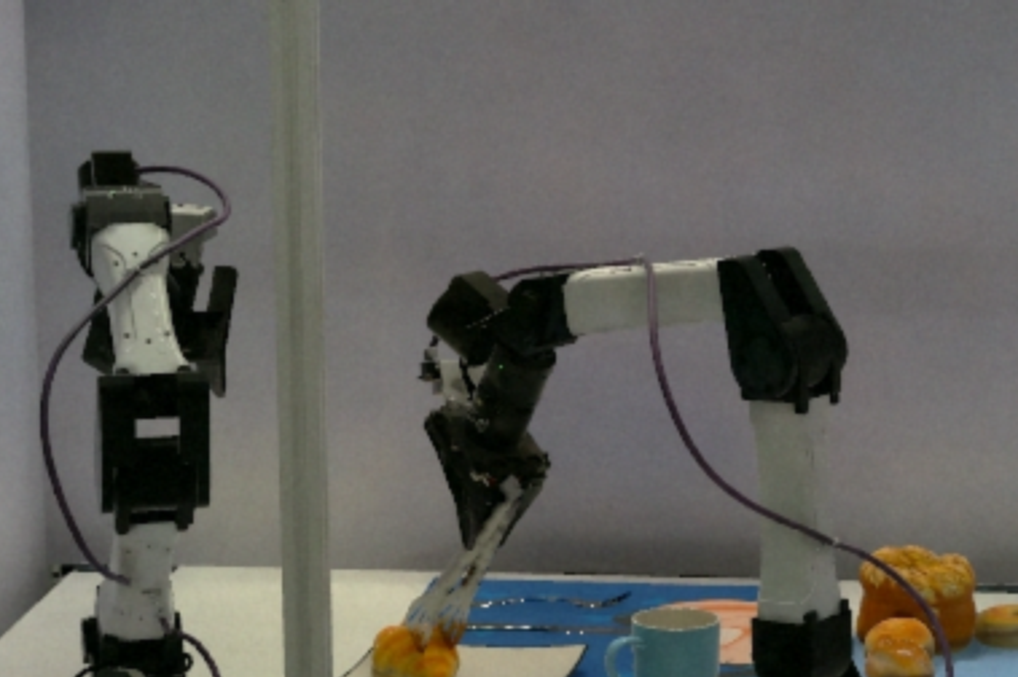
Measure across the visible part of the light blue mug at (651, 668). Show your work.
Actual span ≈ 10.8 cm
Opposite edges: (607, 668), (719, 668)
Span in the image = 719 - 607 = 112 px
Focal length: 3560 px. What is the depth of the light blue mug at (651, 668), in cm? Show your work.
Distance = focal length × actual span / span in the image = 3560 × 10.8 / 112 = 343.3 cm
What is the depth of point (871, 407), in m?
3.885
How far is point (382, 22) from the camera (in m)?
3.861
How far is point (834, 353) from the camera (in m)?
3.070
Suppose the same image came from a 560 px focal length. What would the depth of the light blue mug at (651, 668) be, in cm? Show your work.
Distance = focal length × actual span / span in the image = 560 × 10.8 / 112 = 54.0 cm
